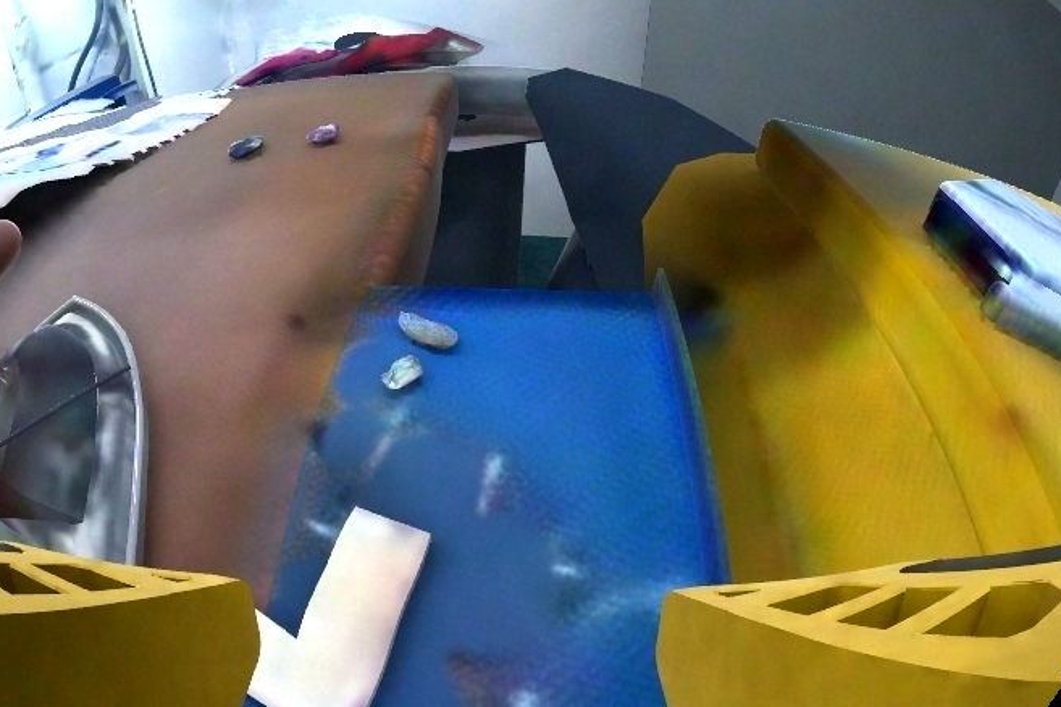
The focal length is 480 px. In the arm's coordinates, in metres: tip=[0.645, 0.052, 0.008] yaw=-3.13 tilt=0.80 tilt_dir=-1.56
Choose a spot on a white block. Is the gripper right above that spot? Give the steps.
White block: at (372, 567)
Where the gripper would land: (470, 670)
Gap right in the image: about -0.031 m
Gap up in the image: about 0.031 m
Image right, in the arm's axes = (cos(yaw), sin(yaw)) = (cos(-3.13), sin(-3.13)) = (-1.000, -0.012)
Image up, in the arm's axes = (-sin(yaw), cos(yaw)) = (0.012, -1.000)
Move = gap right * image right + gap up * image up = -0.031 * (-1.000, -0.012) + 0.031 * (0.012, -1.000) = (0.031, -0.031) m
Goal = tip + move = (0.645, 0.052) + (0.031, -0.031) = (0.676, 0.021) m
Length of the move = sqrt(0.031^2 + (-0.031)^2) = 0.044 m
Lined up (within 0.02 m)? 0.044 >= 0.02, so no
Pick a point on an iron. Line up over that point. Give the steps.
Iron: at (88, 451)
Where the gripper would land: (470, 670)
Gap right in the image: about -0.149 m
Gap up in the image: about 0.051 m
Image right, in the arm's axes = (cos(yaw), sin(yaw)) = (cos(-3.13), sin(-3.13)) = (-1.000, -0.012)
Image up, in the arm's axes = (-sin(yaw), cos(yaw)) = (0.012, -1.000)
Move = gap right * image right + gap up * image up = -0.149 * (-1.000, -0.012) + 0.051 * (0.012, -1.000) = (0.150, -0.049) m
Goal = tip + move = (0.645, 0.052) + (0.150, -0.049) = (0.795, 0.003) m
Length of the move = sqrt(0.150^2 + (-0.049)^2) = 0.158 m
Already lined up (within 0.02 m)? 0.158 >= 0.02, so no
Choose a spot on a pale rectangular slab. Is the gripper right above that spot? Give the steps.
Pale rectangular slab: at (1021, 317)
Where the gripper would land: (470, 670)
Gap right in the image: about 0.275 m
Gap up in the image: about 0.080 m
Image right, in the arm's axes = (cos(yaw), sin(yaw)) = (cos(-3.13), sin(-3.13)) = (-1.000, -0.012)
Image up, in the arm's axes = (-sin(yaw), cos(yaw)) = (0.012, -1.000)
Move = gap right * image right + gap up * image up = 0.275 * (-1.000, -0.012) + 0.080 * (0.012, -1.000) = (-0.274, -0.083) m
Goal = tip + move = (0.645, 0.052) + (-0.274, -0.083) = (0.371, -0.031) m
Length of the move = sqrt((-0.274)^2 + (-0.083)^2) = 0.286 m
Lined up (within 0.02 m)? 0.286 >= 0.02, so no
